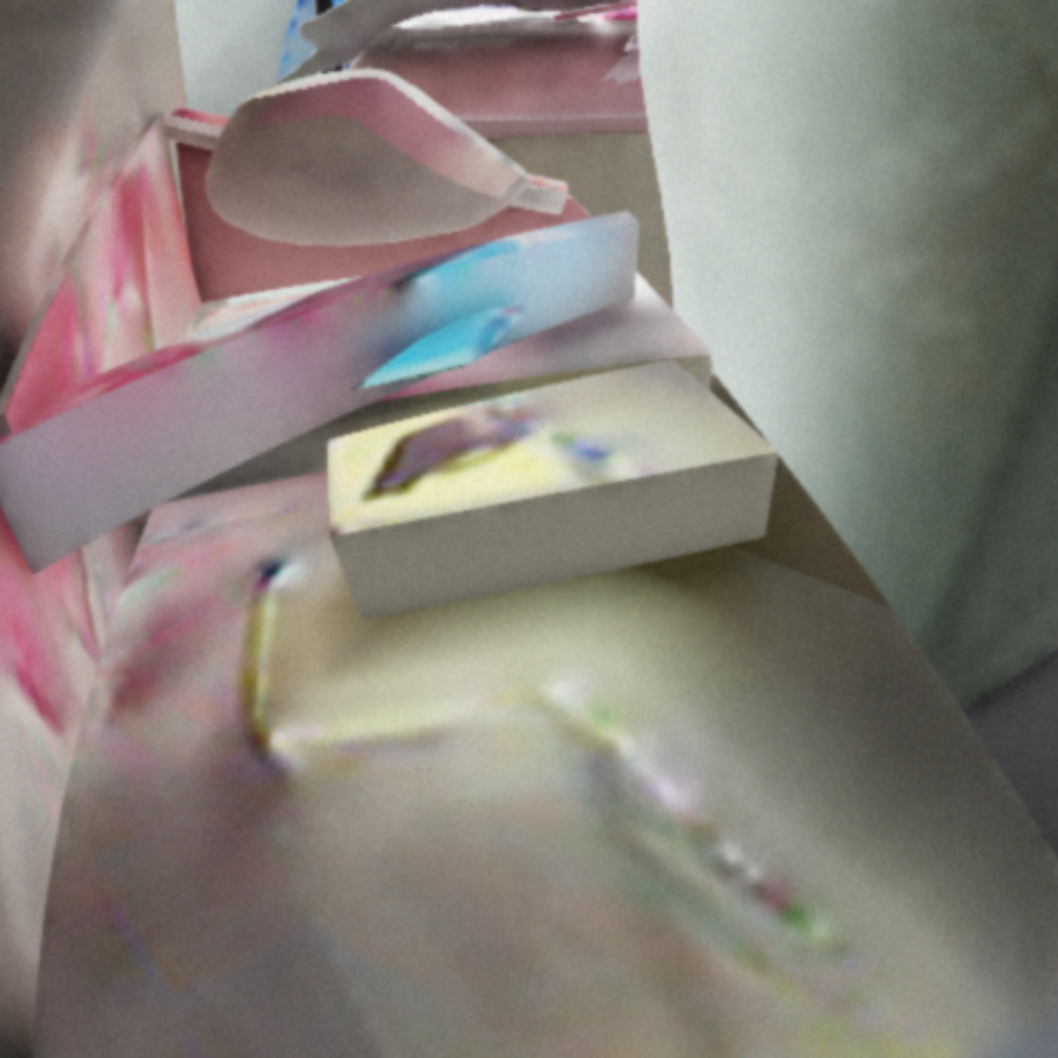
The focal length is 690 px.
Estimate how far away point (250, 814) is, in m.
0.090
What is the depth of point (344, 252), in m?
0.209
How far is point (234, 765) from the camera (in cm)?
9.7
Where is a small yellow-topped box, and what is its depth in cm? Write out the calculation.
Position in the image: (627, 451)
Opposite edges: (329, 531), (761, 438)
Apparent size = sqrt((761 - 329)^2 + (531 - 438)^2) = 442 px
Real size ≈ 7.7 cm
Depth = focal length * real size / apparent size = 690 * 7.7 / 442 = 12.0 cm
